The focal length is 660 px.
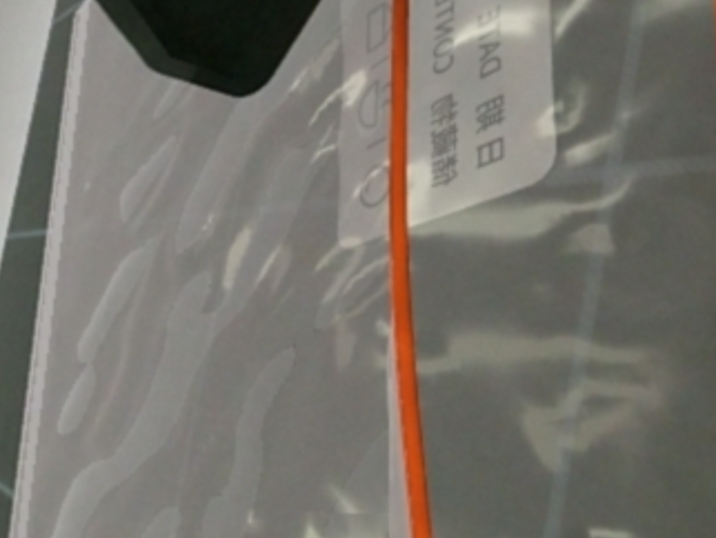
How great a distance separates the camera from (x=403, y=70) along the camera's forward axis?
2.20 inches

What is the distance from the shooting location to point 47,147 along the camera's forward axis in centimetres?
31.6

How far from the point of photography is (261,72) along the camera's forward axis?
7.8cm

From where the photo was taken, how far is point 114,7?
0.225 ft

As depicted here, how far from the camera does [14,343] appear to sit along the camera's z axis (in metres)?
0.29
